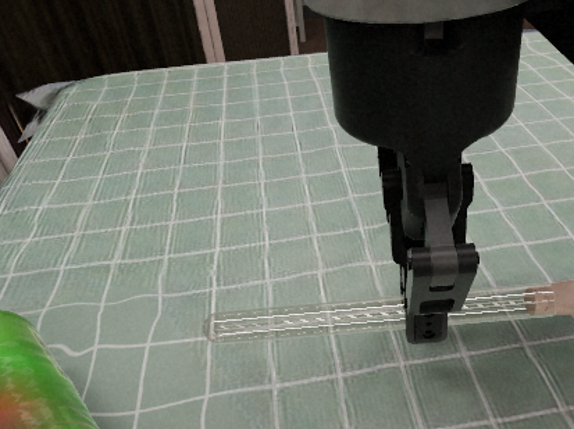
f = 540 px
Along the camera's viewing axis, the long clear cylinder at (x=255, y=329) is 29.7 cm out.
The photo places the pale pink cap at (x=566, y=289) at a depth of 27.5 cm.
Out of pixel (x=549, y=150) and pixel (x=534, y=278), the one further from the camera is pixel (x=549, y=150).
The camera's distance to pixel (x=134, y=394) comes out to 31.8 cm.
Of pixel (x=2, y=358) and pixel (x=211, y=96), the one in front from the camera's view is pixel (x=2, y=358).
